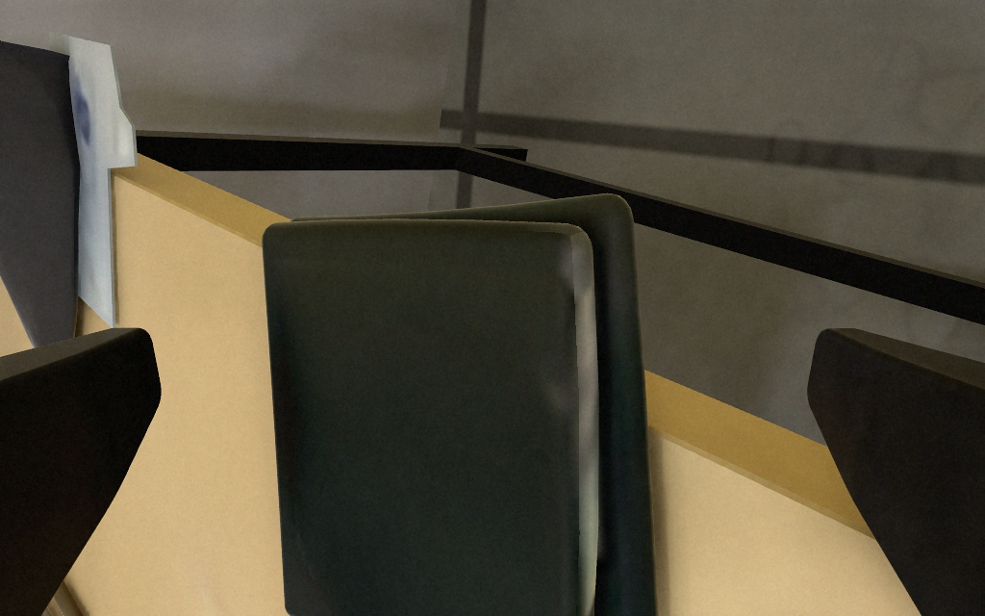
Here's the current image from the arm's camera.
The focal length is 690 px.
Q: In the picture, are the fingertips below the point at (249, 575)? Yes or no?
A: no
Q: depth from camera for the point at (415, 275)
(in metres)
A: 0.127
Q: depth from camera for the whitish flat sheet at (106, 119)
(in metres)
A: 0.224
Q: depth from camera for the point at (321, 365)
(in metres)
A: 0.149
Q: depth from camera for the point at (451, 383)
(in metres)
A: 0.126
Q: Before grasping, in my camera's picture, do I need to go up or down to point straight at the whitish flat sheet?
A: up
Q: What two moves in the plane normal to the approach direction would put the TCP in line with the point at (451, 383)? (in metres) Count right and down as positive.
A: -0.006, 0.018
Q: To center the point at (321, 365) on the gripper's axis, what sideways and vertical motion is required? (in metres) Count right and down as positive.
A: -0.036, 0.025
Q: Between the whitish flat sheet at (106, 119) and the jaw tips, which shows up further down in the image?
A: the jaw tips
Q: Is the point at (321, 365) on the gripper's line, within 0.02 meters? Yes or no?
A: no
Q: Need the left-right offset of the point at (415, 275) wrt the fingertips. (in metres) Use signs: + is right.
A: -0.013
